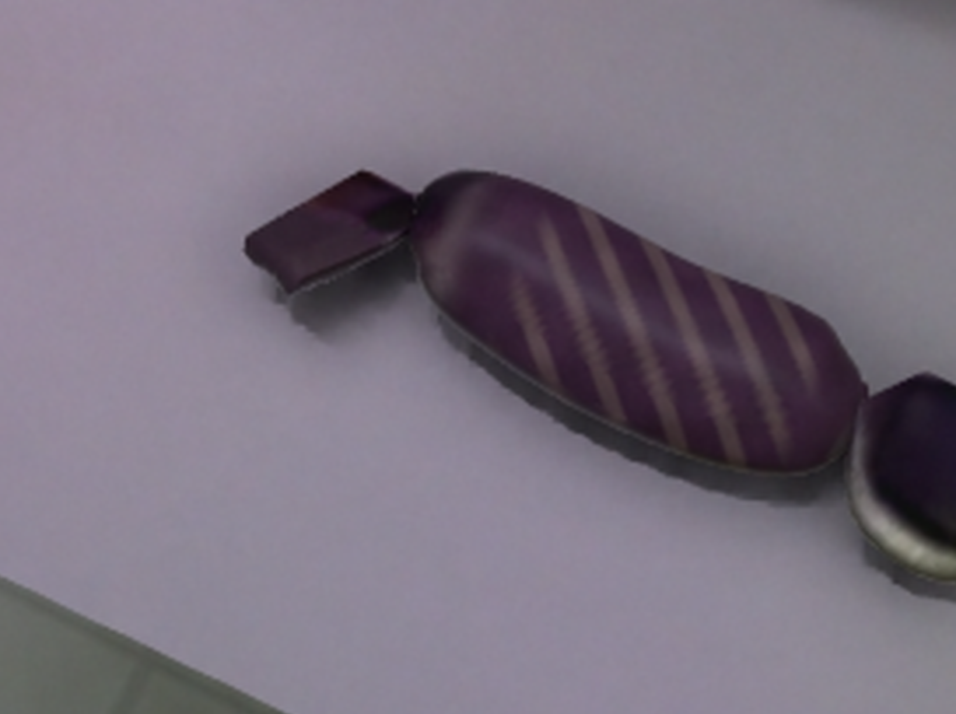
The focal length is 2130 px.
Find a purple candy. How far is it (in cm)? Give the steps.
Position in the image: (639, 306)
Edge pixels: (618, 429), (693, 263)
Span in pixels = √((693 - 618)² + (429 - 263)²) = 182 px
Real span ≈ 1.9 cm
Distance from the camera = focal length · real span / span in pixels = 2130 · 1.9 / 182 = 22.2 cm
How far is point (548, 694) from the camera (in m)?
0.219
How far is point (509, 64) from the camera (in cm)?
24.1
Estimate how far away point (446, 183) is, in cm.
22.6
